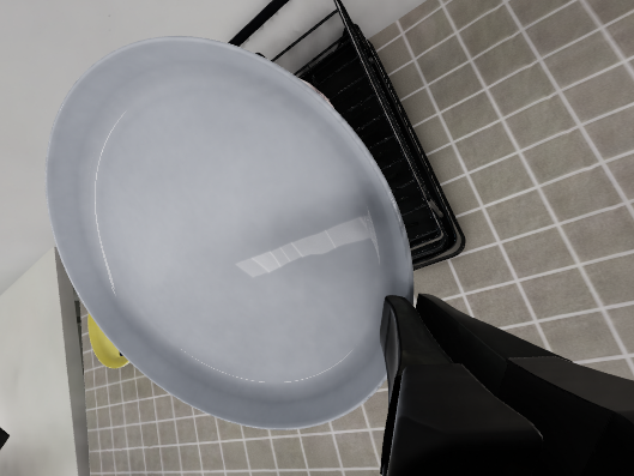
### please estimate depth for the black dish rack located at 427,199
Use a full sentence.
Measured from the camera, the black dish rack located at 427,199 is 0.237 meters away.

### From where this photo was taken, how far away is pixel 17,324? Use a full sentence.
The distance from the camera to pixel 17,324 is 0.814 meters.

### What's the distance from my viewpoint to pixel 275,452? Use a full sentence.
The distance between the camera and pixel 275,452 comes out to 0.407 meters.

